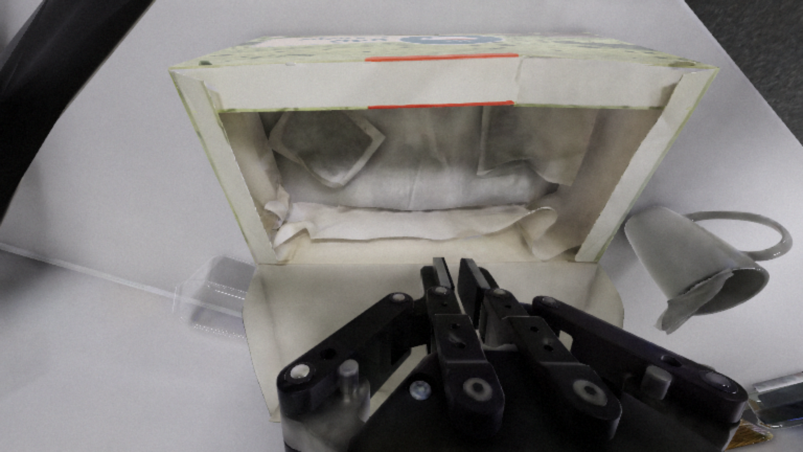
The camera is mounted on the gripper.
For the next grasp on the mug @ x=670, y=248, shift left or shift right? Right
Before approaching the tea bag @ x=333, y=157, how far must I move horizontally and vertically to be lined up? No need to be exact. Left: 3 inches / up: 2 inches
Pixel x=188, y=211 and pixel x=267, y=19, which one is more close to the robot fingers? Pixel x=267, y=19
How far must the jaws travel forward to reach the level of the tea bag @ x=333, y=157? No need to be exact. Approximately 2 inches
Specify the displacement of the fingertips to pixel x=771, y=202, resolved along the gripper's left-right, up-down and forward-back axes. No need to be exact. Right: 15 inches / up: 0 inches / forward: 6 inches
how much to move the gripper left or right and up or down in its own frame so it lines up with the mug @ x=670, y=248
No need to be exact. Right: 9 inches / down: 1 inch
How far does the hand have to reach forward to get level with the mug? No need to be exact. Approximately 4 inches
